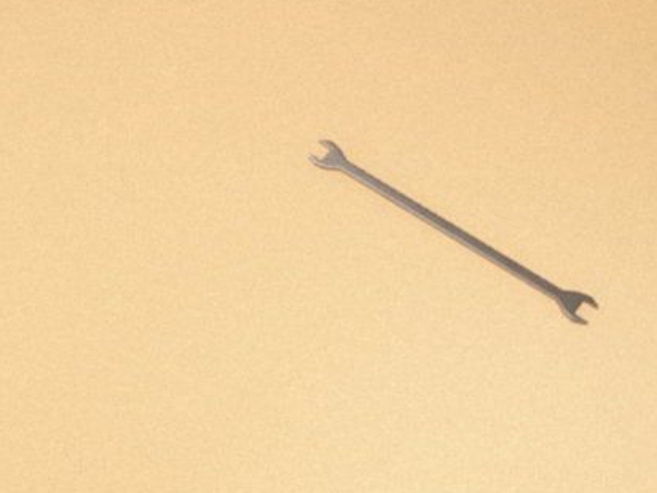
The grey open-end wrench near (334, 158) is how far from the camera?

The grey open-end wrench near (334, 158) lies at roughly 65.2 centimeters from the camera.

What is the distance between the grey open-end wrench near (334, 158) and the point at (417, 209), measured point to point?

The straight-line distance between the grey open-end wrench near (334, 158) and the point at (417, 209) is 5.2 centimeters.

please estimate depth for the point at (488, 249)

The distance from the camera to the point at (488, 249) is 62.6 centimeters.

